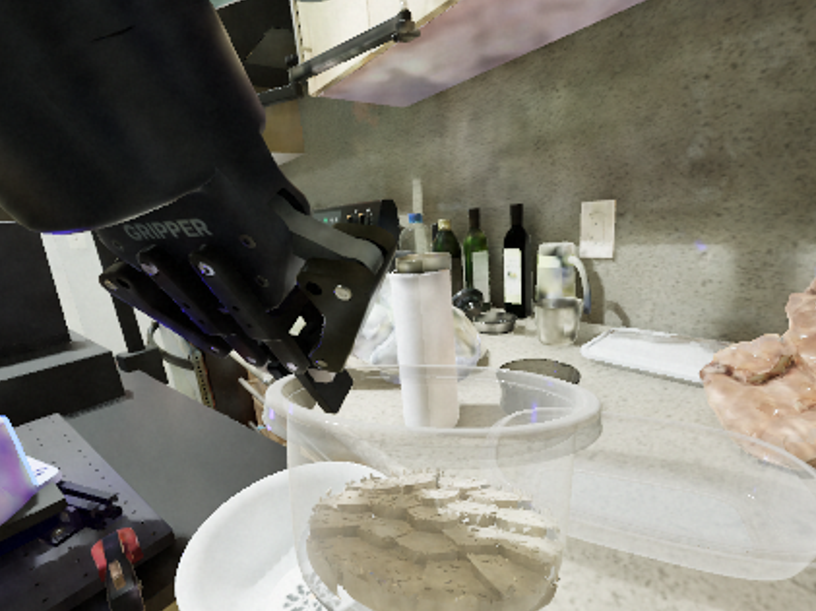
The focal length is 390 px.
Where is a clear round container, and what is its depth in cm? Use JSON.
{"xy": [460, 555], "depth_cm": 11.5}
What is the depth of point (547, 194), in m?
0.877
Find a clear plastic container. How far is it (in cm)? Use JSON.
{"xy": [776, 497], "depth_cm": 31.9}
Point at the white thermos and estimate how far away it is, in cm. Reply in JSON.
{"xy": [427, 305], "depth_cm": 44.5}
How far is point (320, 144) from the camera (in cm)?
161.7
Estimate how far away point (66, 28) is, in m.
0.072
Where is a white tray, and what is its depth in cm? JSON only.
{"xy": [630, 344], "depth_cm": 67.0}
